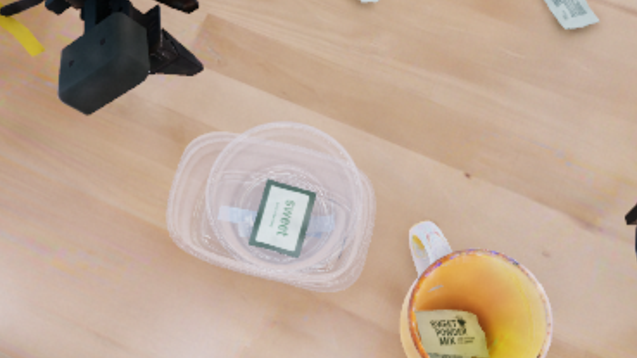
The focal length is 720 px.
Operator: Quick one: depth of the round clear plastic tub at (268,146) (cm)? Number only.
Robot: 52.3
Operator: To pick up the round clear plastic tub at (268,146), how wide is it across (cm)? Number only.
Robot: 10.7
